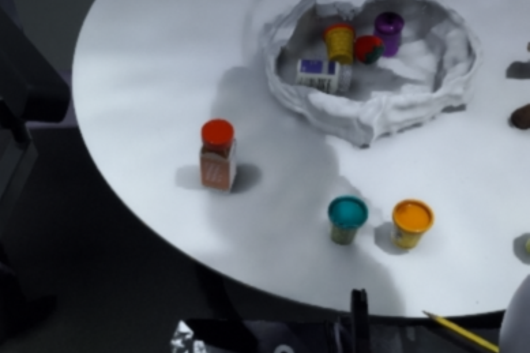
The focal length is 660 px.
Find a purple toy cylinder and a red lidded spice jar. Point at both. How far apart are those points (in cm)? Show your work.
Purple toy cylinder: at (390, 52), depth ≈ 107.1 cm
Red lidded spice jar: at (222, 177), depth ≈ 91.7 cm
Difference in the image plane ≈ 35.4 cm
Depth difference = 107.1 − 91.7 = 15.4 cm
Total distance = √(difference in the image plane² + depth difference²) = √(35.4² + 15.4²) = 38.6 cm
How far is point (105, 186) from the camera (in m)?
1.905
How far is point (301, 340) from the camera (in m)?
0.713
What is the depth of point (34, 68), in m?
0.444
